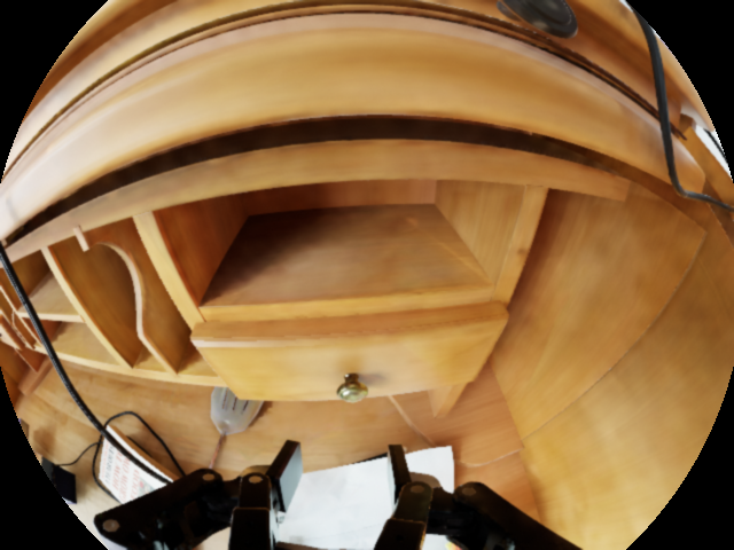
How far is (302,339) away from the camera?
0.144m

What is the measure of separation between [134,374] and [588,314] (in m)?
0.466

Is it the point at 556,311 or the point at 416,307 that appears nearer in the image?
the point at 416,307

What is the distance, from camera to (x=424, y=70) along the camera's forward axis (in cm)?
3.7

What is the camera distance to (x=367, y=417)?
320 millimetres

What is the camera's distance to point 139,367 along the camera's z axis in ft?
0.627

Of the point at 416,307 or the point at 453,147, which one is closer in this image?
the point at 453,147

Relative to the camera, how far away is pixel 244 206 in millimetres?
237

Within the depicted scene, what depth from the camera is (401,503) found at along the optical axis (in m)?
0.064

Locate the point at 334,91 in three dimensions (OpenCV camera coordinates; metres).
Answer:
(-0.006, -0.033, 0.038)

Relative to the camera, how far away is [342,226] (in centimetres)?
22.2

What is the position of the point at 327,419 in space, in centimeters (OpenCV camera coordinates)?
(-5.4, 19.9, 31.7)

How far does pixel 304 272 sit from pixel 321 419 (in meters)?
0.249

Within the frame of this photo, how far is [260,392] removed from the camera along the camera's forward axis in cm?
17.8

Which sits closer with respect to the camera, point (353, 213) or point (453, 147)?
point (453, 147)

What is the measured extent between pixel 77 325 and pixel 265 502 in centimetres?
45.2

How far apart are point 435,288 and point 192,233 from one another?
160 millimetres
